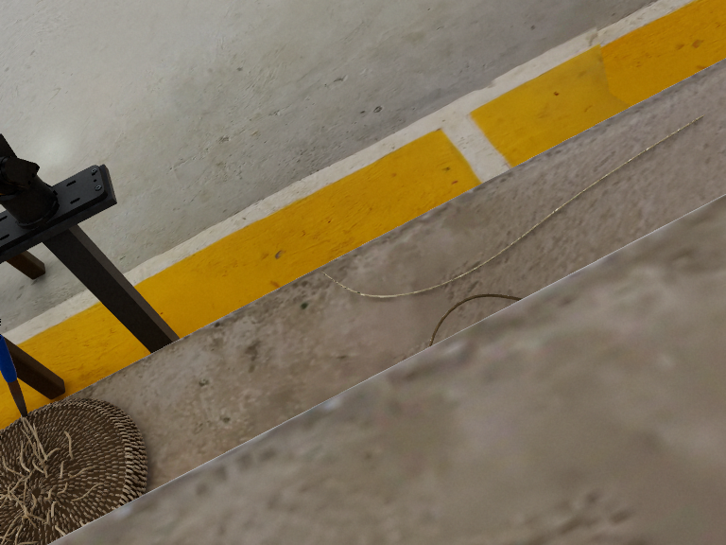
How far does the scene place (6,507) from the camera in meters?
0.88

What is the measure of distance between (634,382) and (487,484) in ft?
0.26

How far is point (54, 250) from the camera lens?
1181mm

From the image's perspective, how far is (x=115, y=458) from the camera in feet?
2.88

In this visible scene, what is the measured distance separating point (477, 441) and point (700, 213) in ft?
0.51

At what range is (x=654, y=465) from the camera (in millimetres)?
330

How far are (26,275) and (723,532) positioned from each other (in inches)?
63.12

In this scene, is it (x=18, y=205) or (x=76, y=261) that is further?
(x=76, y=261)

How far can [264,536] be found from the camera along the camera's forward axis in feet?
1.19

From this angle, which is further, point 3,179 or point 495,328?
point 3,179

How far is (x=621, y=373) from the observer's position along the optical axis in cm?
35.8

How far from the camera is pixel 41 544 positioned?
841 millimetres

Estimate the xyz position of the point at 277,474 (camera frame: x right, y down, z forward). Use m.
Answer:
(-0.040, 0.093, 0.377)

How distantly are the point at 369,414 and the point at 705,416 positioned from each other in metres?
0.15

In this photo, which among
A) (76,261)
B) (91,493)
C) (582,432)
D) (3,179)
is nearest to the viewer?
(582,432)

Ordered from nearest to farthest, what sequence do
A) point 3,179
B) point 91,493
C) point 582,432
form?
point 582,432
point 91,493
point 3,179

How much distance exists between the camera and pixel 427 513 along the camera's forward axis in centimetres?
34.6

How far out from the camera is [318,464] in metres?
0.37

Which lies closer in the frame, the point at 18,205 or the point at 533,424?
the point at 533,424

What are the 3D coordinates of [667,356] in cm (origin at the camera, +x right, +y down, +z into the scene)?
(13.3, 3.7, 35.6)

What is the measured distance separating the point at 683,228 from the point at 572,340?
0.08 m

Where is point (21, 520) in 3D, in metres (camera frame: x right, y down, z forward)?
(-0.362, 0.263, 0.863)

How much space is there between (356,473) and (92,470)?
1.963 feet
